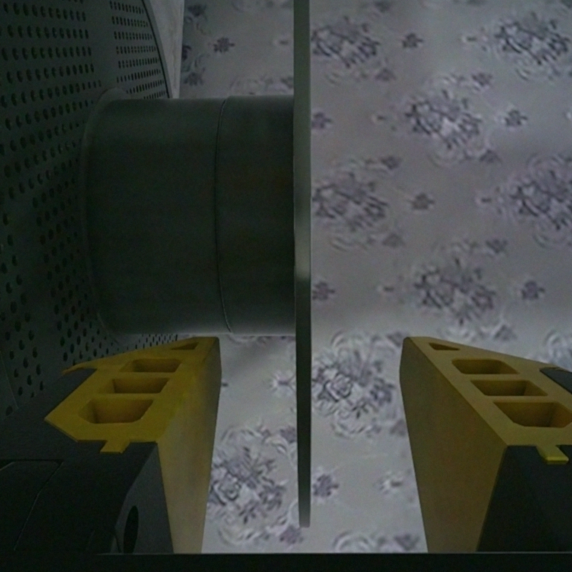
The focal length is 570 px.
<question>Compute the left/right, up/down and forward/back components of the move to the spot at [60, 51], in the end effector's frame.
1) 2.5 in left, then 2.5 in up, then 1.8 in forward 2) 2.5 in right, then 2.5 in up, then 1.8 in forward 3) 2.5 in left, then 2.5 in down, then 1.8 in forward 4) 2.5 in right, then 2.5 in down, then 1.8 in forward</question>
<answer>1</answer>
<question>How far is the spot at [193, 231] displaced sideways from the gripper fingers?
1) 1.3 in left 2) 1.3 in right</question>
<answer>1</answer>
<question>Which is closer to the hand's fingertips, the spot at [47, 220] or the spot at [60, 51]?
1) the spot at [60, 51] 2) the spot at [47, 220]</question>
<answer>2</answer>
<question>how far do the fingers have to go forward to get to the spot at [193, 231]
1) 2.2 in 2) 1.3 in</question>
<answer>2</answer>
